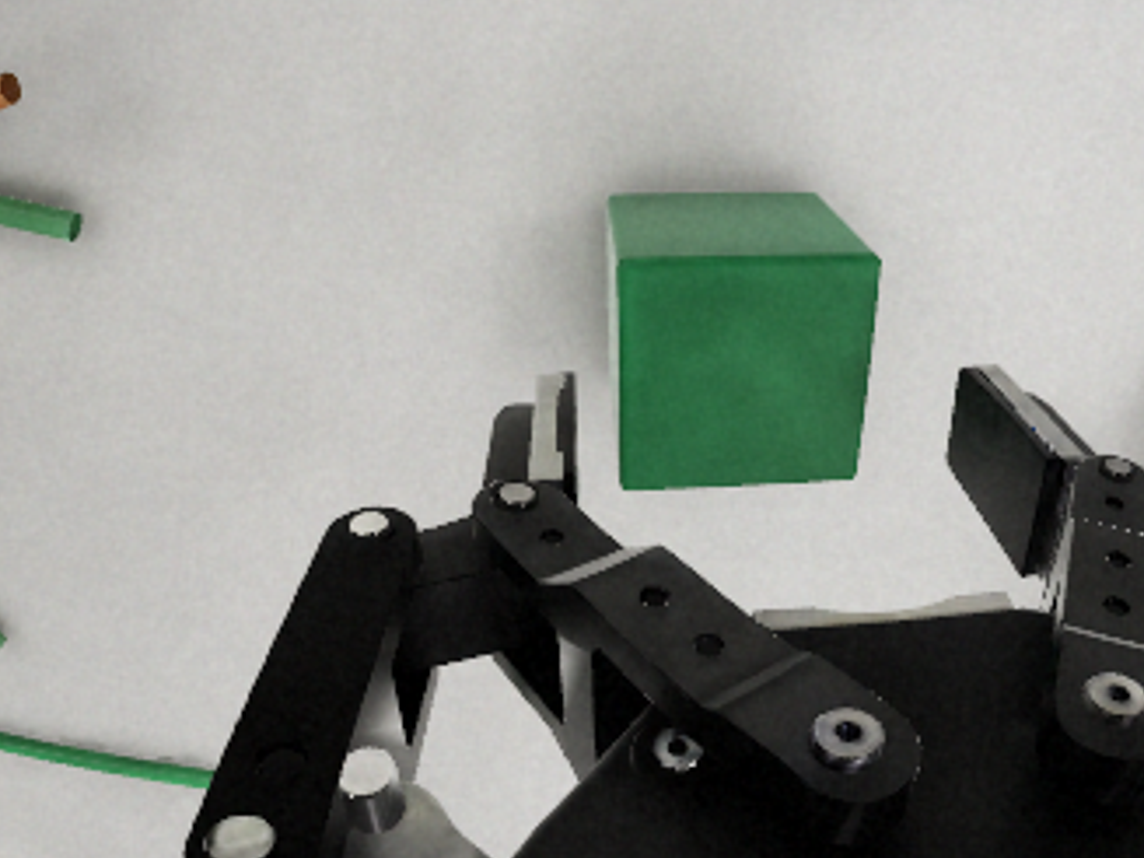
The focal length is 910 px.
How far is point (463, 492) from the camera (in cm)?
23.9
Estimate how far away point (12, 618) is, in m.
0.26
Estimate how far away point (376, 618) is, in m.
0.10
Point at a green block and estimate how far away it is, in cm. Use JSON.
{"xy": [764, 341], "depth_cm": 17.0}
